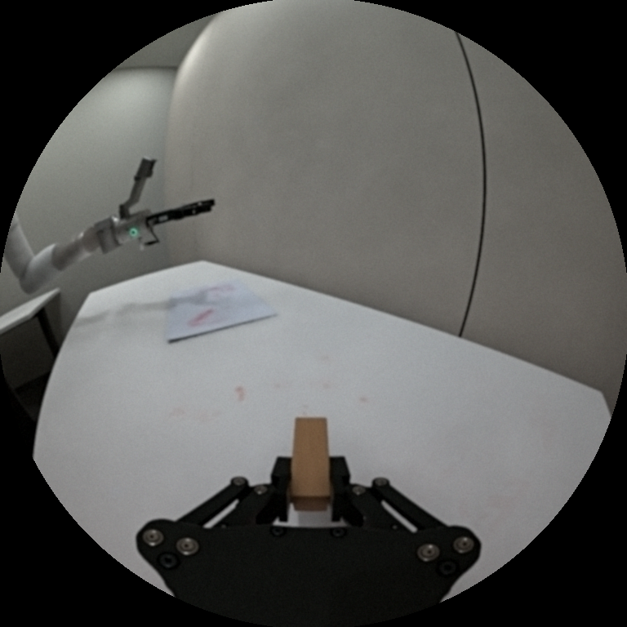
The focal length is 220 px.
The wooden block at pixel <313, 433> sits 9.6 centimeters from the camera.
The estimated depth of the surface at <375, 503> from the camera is 5.2 centimeters.
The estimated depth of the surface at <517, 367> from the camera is 21.7 centimeters.
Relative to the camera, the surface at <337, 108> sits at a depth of 30.8 centimeters.
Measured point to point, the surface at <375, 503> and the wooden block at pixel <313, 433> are 4.9 centimeters apart.
